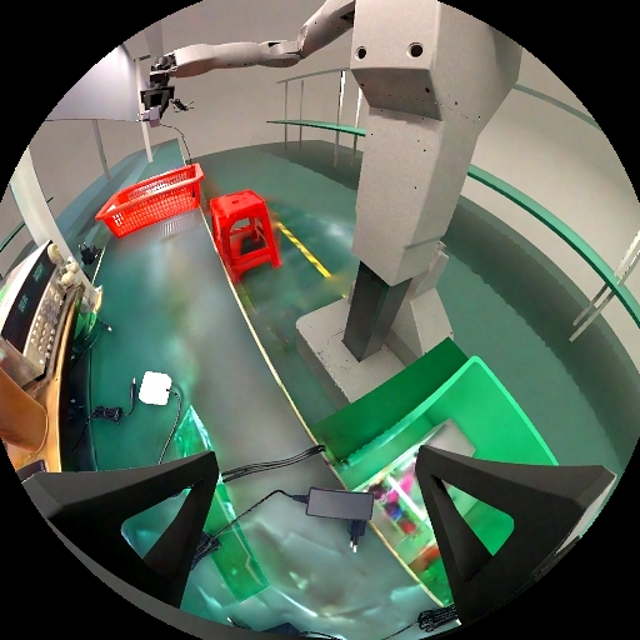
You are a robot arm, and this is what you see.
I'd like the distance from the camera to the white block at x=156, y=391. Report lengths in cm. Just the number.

23.5

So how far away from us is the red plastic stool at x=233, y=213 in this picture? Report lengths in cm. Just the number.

122.2

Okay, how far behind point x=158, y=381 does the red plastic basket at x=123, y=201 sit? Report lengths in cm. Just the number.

33.5

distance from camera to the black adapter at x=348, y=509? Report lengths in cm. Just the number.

16.0

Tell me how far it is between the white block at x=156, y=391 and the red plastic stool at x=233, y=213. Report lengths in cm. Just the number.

126.0

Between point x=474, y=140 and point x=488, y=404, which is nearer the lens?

point x=474, y=140

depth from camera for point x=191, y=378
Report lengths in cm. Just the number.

27.4

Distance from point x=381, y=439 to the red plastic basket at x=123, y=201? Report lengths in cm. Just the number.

108.2

